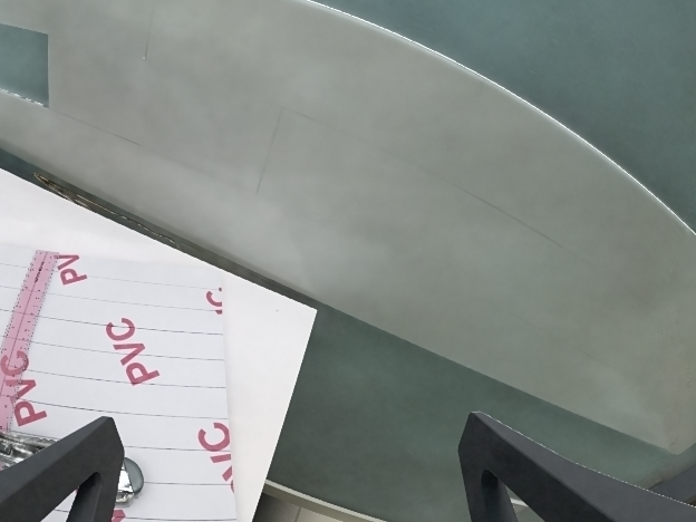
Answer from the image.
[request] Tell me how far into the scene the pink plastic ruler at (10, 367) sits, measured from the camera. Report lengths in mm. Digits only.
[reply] 250
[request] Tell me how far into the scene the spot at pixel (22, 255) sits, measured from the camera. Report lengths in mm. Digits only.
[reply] 332
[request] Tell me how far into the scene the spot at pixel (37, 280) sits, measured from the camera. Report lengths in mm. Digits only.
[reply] 321
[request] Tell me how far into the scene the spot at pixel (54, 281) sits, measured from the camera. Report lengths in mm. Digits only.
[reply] 332
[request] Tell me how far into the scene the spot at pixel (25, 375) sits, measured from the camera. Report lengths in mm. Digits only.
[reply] 255
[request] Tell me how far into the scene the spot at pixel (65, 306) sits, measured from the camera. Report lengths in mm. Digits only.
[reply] 320
